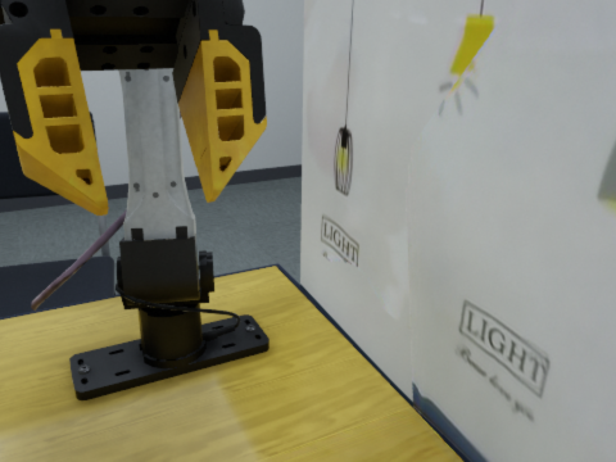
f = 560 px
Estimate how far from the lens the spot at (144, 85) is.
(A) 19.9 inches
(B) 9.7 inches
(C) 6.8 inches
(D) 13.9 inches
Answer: (A)
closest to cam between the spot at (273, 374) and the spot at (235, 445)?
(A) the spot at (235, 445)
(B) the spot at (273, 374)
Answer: (A)
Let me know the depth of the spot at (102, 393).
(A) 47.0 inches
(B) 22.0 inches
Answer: (B)
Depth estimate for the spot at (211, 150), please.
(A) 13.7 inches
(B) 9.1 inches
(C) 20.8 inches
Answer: (B)
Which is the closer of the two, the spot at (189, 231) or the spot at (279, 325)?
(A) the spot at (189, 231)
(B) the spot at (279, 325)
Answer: (A)
